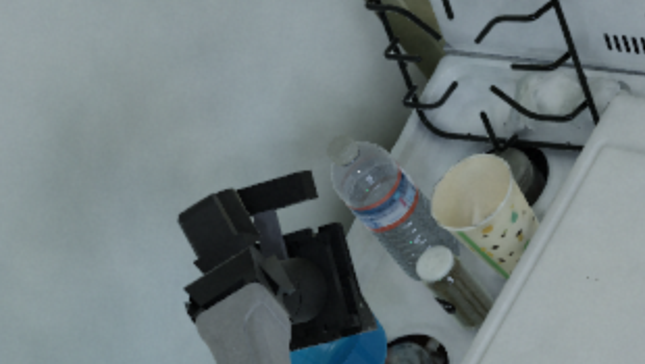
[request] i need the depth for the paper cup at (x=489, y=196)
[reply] 300 cm
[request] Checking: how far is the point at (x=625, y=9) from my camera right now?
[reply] 300 cm
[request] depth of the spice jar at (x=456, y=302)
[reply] 296 cm
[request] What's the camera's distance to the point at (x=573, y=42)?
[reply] 296 cm
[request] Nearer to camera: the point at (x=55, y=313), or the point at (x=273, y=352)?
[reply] the point at (x=273, y=352)
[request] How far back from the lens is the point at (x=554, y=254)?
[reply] 291 cm
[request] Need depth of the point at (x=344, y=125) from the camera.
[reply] 318 cm
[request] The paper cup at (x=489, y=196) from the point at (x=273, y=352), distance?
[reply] 57 cm
